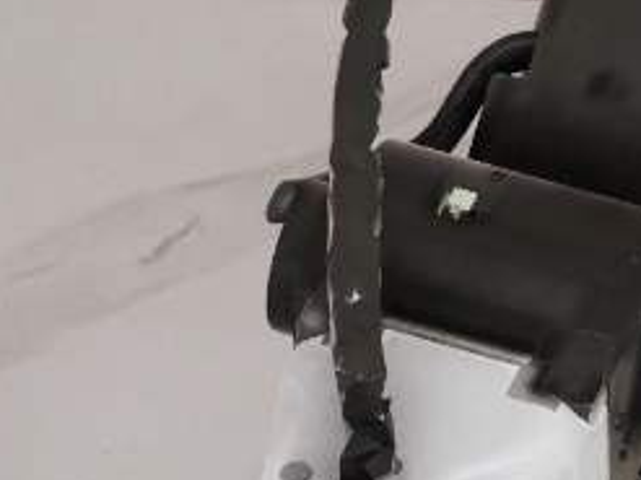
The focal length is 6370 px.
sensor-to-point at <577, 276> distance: 1.25 meters
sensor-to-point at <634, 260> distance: 1.26 meters
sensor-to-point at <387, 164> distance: 1.28 meters
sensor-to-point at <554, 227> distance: 1.26 meters
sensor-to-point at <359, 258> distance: 1.20 meters
